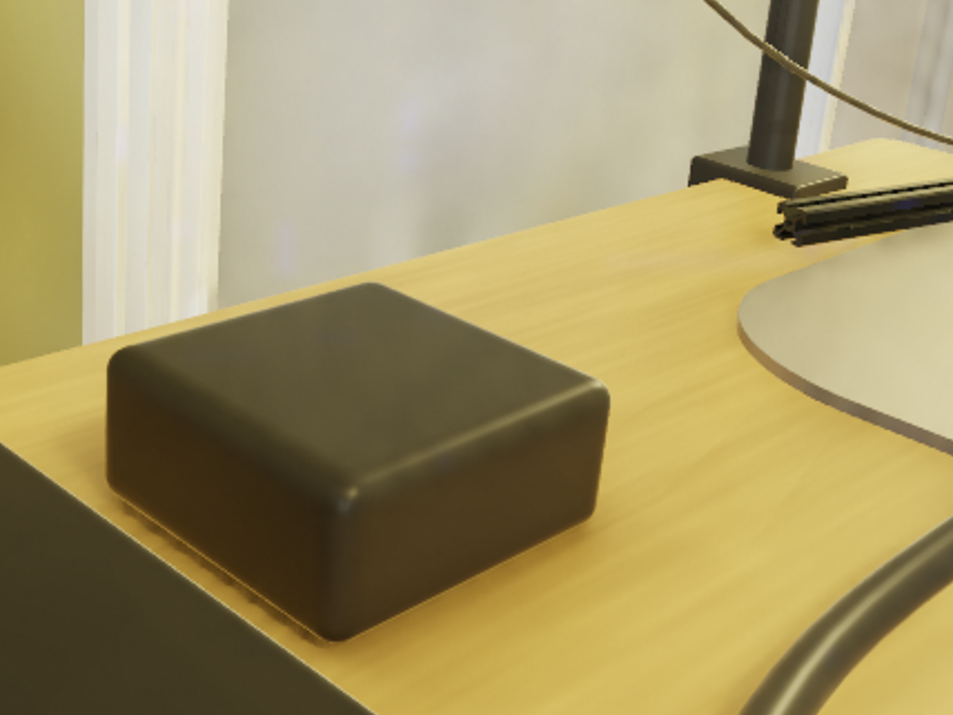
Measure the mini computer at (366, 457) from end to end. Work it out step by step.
True span ≈ 14.6 cm
Opposite edges: (149, 516), (609, 393)
Apparent span = √((609 − 149)² + (516 − 393)²) = 476 px
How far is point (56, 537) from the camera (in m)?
0.266
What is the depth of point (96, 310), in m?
1.296
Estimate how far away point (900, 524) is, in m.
0.483
